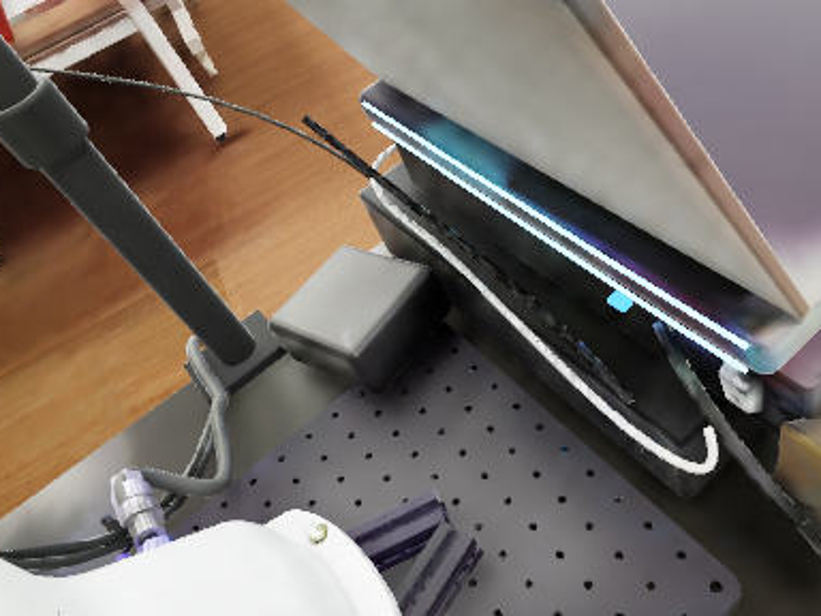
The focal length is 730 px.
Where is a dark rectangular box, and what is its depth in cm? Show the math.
Position in the image: (366, 332)
Opposite edges: (316, 368), (405, 261)
Apparent size = sqrt((405 - 316)^2 + (368 - 261)^2) = 139 px
Physical size: about 11.1 cm
Depth = focal length * physical size / apparent size = 730 * 11.1 / 139 = 58.3 cm
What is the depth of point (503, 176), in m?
0.44
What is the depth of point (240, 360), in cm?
62.1
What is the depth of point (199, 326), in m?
0.58
